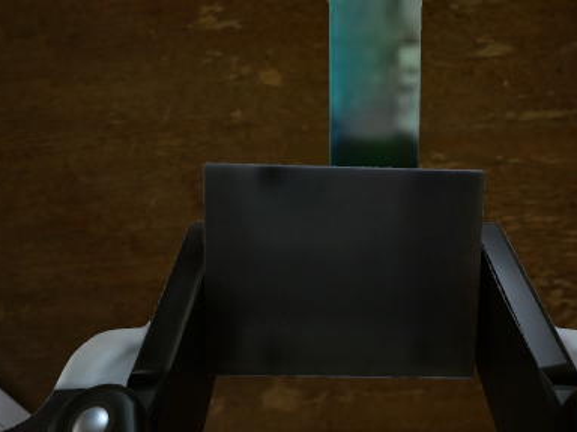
Taking the point at (179, 302) as the reference, the point at (546, 296) is farther away by 0.11 meters.
In this image, the depth of the point at (340, 129) is roughly 0.08 meters.
The depth of the point at (496, 107) is 0.18 meters.
Looking at the point at (41, 159) and the point at (427, 309), the camera sits closer to the point at (427, 309).
The direct distance between the point at (496, 107) and the point at (427, 309) works out to 0.14 meters.
The straight-line distance between the point at (317, 306) and the point at (546, 296) is 0.16 meters.
In camera coordinates, the point at (317, 306) has a depth of 0.07 meters.
